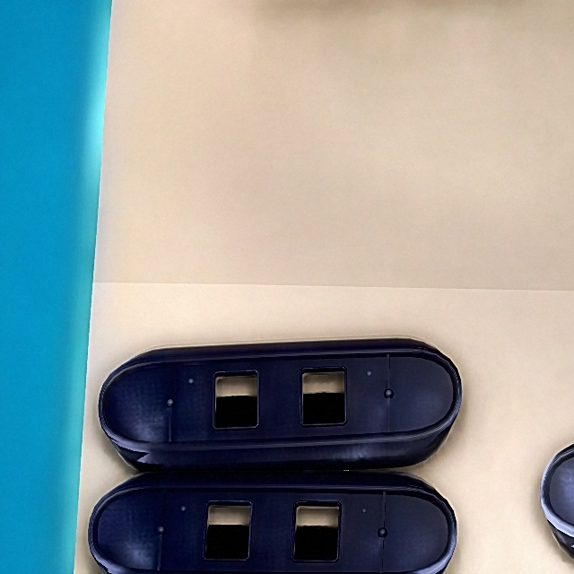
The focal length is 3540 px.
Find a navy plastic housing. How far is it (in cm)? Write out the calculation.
Position in the image: (382, 377)
Endpoints: (98, 412), (461, 398)
Size in the image = √((461 − 98)² + (412 − 398)²) = 363 px
True size ≈ 15.6 cm
Depth = focal length × true size ÷ size in the image = 3540 × 15.6 ÷ 363 = 152.1 cm
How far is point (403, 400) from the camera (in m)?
1.510
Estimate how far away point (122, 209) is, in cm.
157.4
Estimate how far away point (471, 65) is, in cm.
158.9
